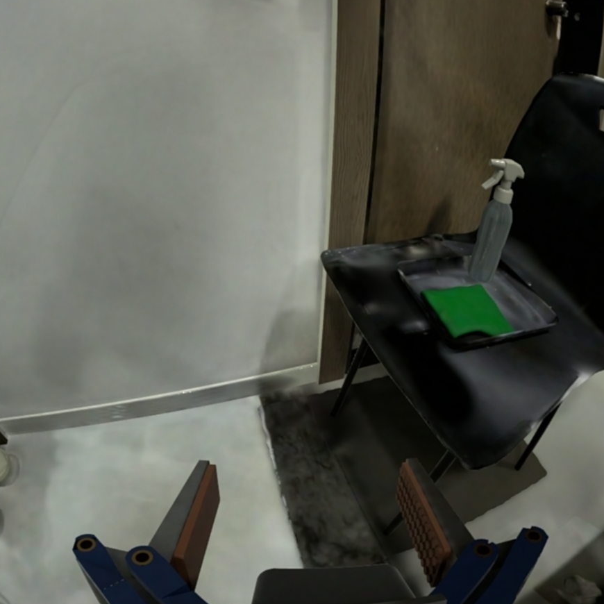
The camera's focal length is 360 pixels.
Input: Please tell me the depth of the clear spray bottle @ column 492, row 248 as seen from the camera. Give it in centimetres.
Output: 50.6 centimetres
Input: Between the green cloth @ column 477, row 309 and the clear spray bottle @ column 492, row 248, what's the distance in centimetres?
Output: 11.4 centimetres
Input: What's the camera's distance to the green cloth @ column 477, row 309 in centimetres?
Output: 46.8 centimetres
